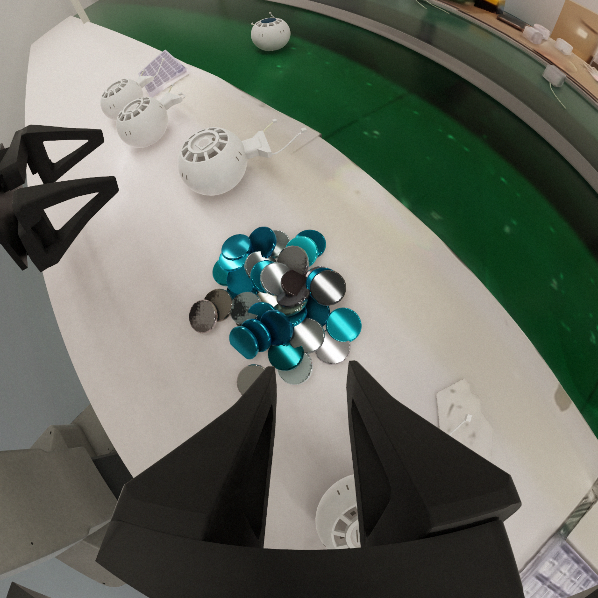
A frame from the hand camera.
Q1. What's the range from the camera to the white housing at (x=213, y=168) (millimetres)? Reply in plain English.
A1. Estimated at 227 millimetres.

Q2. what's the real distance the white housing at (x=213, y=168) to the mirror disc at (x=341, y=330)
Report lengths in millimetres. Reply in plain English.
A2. About 167 millimetres, straight-line.

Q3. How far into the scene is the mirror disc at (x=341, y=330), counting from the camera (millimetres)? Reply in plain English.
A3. Depth: 223 millimetres.

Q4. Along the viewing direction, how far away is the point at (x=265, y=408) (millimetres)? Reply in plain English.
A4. Looks like 88 millimetres.

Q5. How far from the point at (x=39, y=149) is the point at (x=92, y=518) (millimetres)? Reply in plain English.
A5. Around 568 millimetres, point to point.

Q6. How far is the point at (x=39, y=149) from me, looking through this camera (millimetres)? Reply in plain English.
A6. It's about 174 millimetres away.

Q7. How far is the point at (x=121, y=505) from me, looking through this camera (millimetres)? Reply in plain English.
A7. Approximately 38 millimetres.

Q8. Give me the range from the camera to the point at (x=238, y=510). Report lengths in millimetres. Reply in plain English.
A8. That's 54 millimetres.

